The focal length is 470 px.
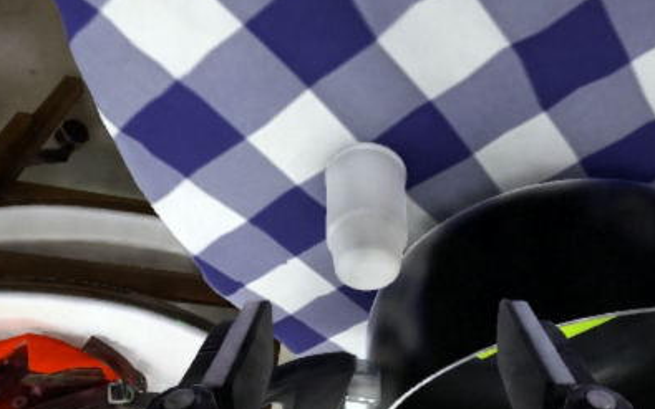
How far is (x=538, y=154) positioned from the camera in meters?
0.25

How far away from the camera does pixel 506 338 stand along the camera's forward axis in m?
0.12

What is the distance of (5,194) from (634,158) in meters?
0.92

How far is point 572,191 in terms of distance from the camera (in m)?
0.22

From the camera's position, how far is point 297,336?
361 mm

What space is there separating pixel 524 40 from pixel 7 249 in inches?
32.09

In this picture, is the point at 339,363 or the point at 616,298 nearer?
the point at 616,298

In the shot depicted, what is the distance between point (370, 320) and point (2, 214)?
2.158ft

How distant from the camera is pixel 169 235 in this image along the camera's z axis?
763 millimetres

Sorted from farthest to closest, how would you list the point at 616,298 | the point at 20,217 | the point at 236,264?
the point at 20,217, the point at 236,264, the point at 616,298

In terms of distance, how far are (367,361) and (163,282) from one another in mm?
586

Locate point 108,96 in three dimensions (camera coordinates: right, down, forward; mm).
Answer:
(-103, -52, 239)

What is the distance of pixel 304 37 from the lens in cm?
21.4

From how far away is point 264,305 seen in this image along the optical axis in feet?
0.42

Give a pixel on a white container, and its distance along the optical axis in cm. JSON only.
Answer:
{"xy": [373, 237], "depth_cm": 20.3}

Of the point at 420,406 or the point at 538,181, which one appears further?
the point at 420,406

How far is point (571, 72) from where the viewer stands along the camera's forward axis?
21.5 cm

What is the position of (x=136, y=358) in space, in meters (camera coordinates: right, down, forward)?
(-0.267, 0.219, 0.715)
